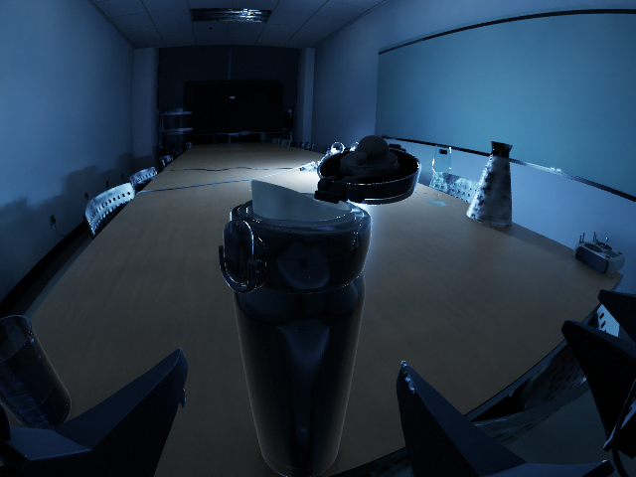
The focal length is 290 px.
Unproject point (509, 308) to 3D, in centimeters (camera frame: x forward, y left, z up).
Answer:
(39.7, -31.7, -11.6)

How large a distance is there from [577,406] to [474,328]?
129.7 centimetres

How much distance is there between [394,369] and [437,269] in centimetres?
29.0

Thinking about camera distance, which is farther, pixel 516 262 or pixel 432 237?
pixel 432 237

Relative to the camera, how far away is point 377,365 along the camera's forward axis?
30.0cm

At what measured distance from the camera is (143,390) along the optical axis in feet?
0.232

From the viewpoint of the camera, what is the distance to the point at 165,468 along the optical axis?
0.527ft

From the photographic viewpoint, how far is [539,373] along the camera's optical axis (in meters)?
0.588

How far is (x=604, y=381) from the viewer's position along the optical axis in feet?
0.305

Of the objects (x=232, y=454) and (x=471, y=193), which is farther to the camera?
(x=471, y=193)

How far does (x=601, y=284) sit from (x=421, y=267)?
0.492m

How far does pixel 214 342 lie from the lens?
0.321 meters

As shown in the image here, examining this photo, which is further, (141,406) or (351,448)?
(351,448)

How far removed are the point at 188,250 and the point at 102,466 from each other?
0.560 m

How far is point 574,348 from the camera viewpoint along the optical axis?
4.62 inches

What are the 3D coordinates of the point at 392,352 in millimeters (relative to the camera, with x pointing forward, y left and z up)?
(320, -89, -136)

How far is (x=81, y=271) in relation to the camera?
0.436 metres
